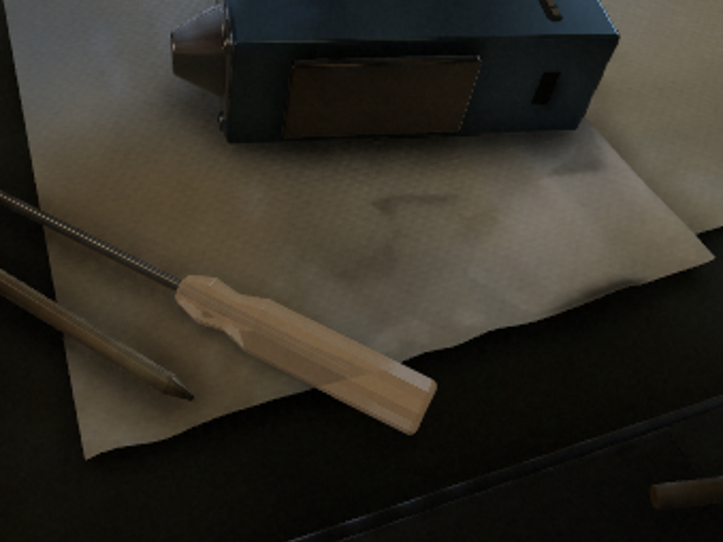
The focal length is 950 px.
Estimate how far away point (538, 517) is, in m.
0.21
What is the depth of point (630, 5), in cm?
39.8
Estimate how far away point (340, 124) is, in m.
0.30
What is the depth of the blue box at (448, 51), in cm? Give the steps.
True size: about 14.0 cm
Endpoints: (171, 51), (614, 51)
Apparent size = 614 - 171 = 443 px
Distance from the camera = focal length * true size / apparent size = 950 * 14.0 / 443 = 30.0 cm
